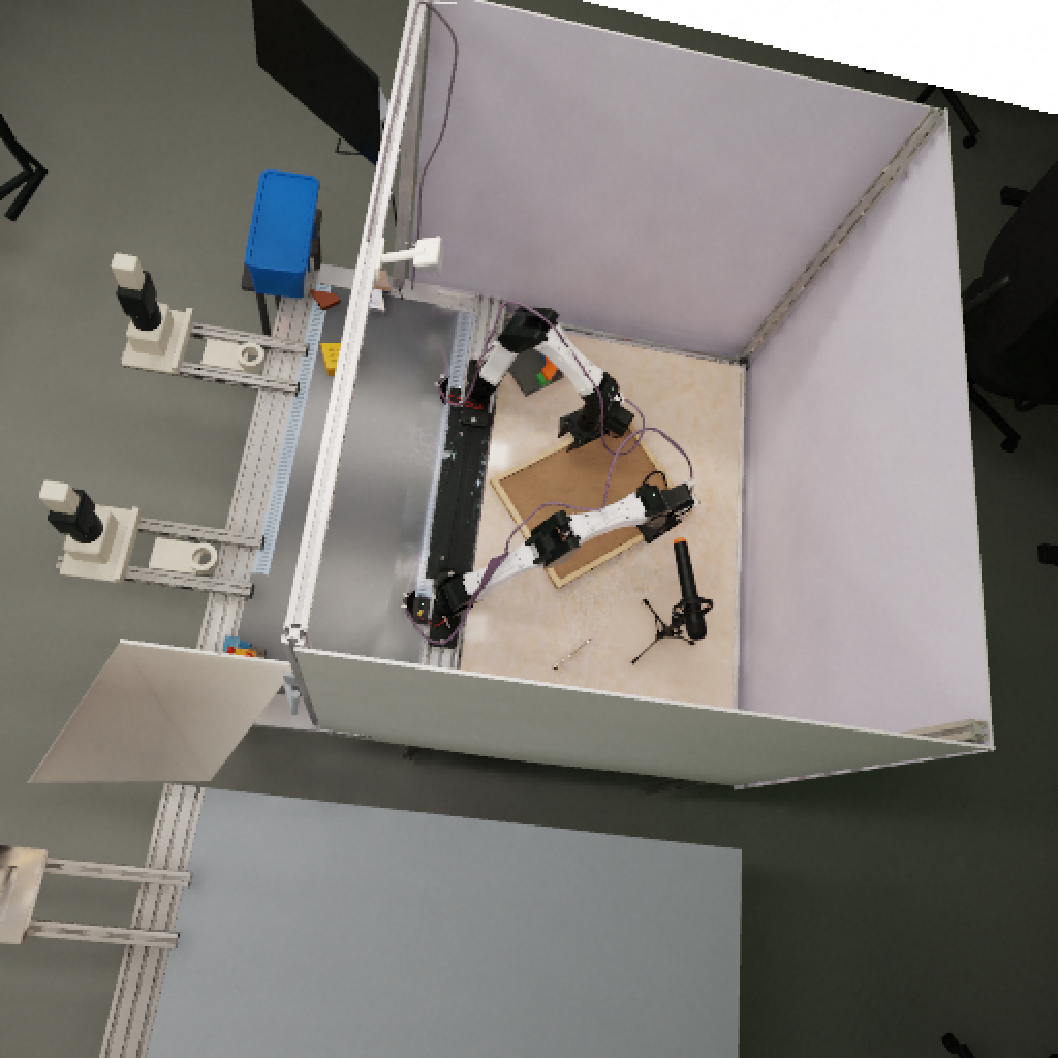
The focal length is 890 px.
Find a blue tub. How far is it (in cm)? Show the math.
Position in the image: (275, 220)
Opposite edges: (271, 295), (293, 173)
Size in pixels = √((293 − 271)² + (295 − 173)²) = 124 px
Real size ≈ 34.3 cm
Distance = focal length × real size / size in pixels = 890 × 34.3 / 124 = 246.2 cm
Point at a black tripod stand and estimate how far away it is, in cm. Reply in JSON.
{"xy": [676, 614], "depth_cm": 207.1}
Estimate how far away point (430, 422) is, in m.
2.38
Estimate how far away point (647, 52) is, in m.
1.74
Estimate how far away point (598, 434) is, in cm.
230.2
